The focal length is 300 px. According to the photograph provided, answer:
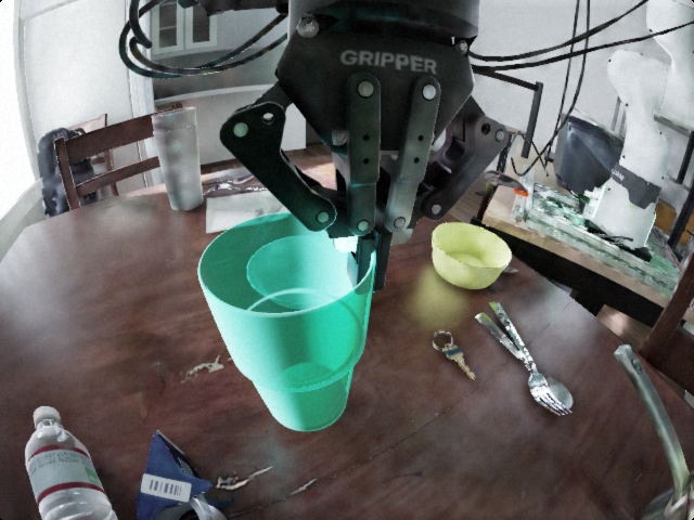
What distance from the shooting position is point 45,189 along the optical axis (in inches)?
36.48

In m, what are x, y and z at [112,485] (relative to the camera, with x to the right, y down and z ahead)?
(-0.196, 0.189, 0.141)

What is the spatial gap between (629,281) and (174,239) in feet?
2.85

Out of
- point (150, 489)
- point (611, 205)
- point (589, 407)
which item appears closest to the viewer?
point (150, 489)

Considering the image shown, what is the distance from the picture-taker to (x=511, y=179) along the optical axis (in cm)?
55.7

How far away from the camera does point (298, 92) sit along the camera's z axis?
92 mm

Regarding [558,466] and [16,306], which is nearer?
[558,466]

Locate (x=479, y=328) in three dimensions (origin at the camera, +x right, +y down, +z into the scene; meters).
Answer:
(0.158, 0.082, 0.324)

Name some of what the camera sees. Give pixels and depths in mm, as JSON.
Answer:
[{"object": "tall grey cup", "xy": [179, 157], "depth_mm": 468}, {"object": "small blue container", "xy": [176, 493], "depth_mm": 120}, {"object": "yellow green bowl", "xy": [465, 244], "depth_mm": 448}, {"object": "clear water bottle", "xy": [64, 444], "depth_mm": 120}, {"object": "pot", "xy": [625, 362], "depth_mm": 156}, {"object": "teal green cup", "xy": [275, 321], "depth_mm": 107}]

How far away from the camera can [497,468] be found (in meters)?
0.19

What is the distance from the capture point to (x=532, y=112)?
0.92m

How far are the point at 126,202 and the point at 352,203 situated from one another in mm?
716

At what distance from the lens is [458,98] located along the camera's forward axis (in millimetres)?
106

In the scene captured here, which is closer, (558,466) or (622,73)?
(558,466)

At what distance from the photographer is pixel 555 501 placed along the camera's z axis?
0.490 ft

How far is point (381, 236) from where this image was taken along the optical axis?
0.14 meters

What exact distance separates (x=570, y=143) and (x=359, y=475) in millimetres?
849
